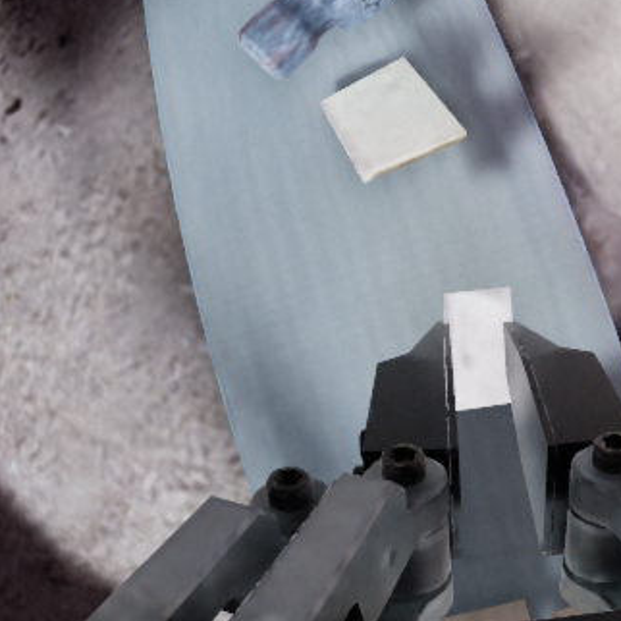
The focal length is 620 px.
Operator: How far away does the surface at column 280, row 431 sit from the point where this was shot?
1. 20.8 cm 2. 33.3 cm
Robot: 1
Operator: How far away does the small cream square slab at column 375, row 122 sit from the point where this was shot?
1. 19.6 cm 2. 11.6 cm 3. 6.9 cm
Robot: 1
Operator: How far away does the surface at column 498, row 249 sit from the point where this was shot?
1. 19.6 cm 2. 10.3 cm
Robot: 1
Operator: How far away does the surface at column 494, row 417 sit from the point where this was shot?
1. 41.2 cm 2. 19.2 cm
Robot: 2
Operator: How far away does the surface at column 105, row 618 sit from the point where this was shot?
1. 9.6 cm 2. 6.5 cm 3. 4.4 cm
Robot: 3
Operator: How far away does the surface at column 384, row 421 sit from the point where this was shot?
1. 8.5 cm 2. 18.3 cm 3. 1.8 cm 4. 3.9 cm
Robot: 1
